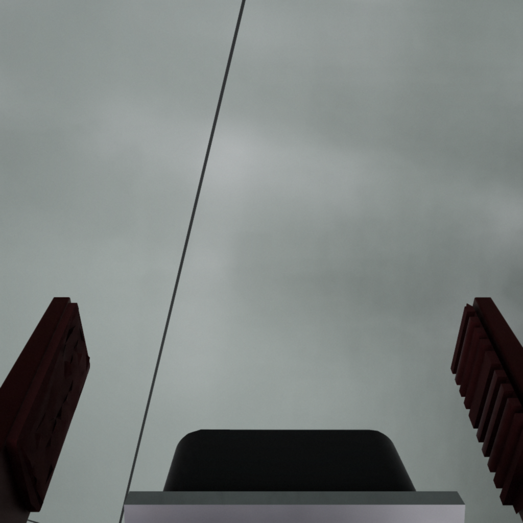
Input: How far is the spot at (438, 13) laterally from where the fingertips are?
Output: right by 128 millimetres
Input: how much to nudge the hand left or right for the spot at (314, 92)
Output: right by 38 millimetres
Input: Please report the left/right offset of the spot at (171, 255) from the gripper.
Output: left by 80 millimetres
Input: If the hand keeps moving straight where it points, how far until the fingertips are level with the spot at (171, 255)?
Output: about 321 millimetres
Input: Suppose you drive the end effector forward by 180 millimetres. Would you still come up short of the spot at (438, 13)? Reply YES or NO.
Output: YES
